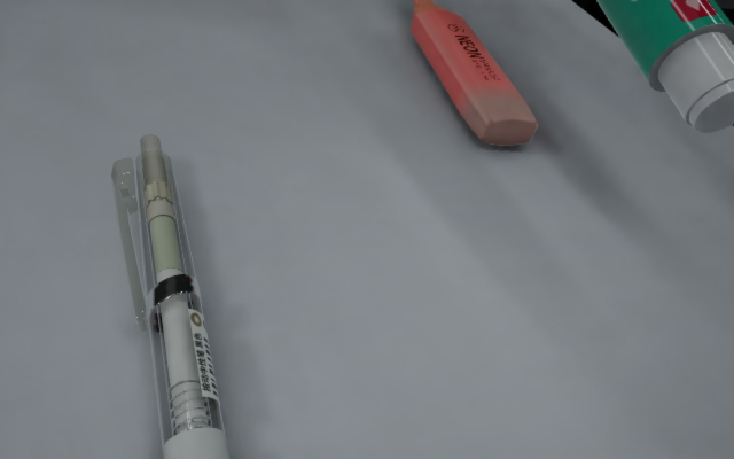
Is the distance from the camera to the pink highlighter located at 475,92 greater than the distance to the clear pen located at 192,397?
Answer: Yes.
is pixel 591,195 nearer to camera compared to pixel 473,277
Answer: No.
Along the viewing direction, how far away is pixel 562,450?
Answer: 14.5 cm.
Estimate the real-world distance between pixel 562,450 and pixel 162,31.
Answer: 19.5 cm.
